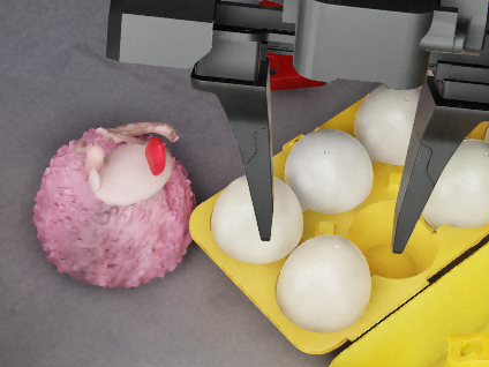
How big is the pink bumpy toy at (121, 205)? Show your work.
True span ~ 7.0 cm
Edge pixels: (35, 225), (191, 190)
Apparent span = sqrt((191 - 35)**2 + (225 - 190)**2) = 160 px
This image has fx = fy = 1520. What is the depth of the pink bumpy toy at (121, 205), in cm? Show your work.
Distance = focal length * true span / apparent span = 1520 * 7.0 / 160 = 66.5 cm
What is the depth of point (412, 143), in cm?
62.8
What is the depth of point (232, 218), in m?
0.656
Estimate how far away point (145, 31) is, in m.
0.565
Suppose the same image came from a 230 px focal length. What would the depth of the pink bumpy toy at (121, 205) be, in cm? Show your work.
Distance = focal length * true span / apparent span = 230 * 7.0 / 160 = 10.1 cm
